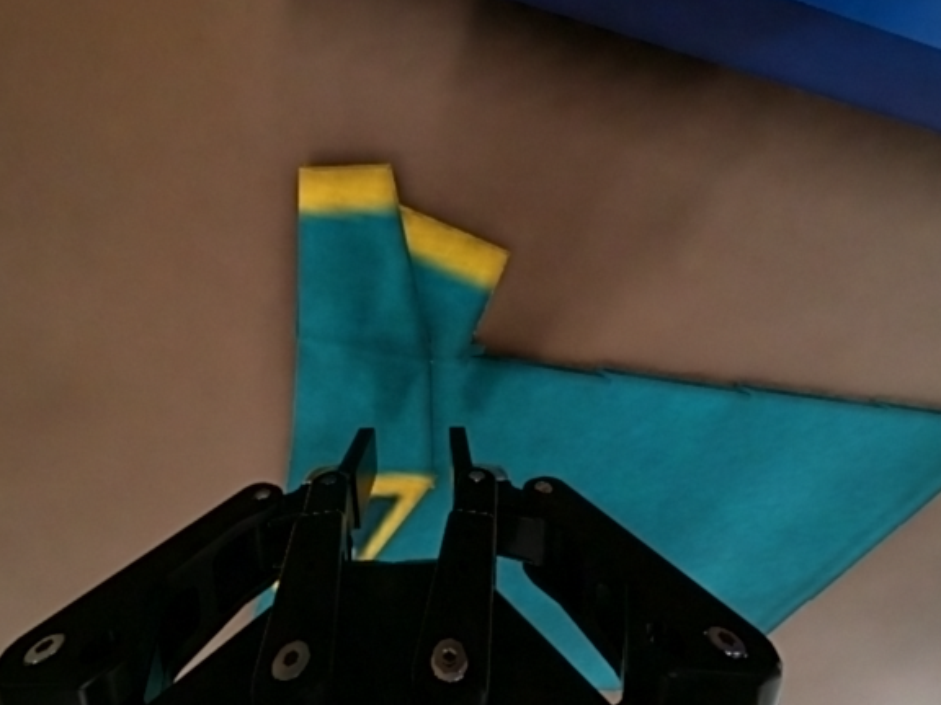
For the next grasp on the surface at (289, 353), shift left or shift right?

left

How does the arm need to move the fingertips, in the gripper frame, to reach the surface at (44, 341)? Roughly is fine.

17 centimetres to the left, then 5 centimetres up, then 1 centimetre forward

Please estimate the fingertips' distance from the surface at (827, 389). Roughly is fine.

20 centimetres

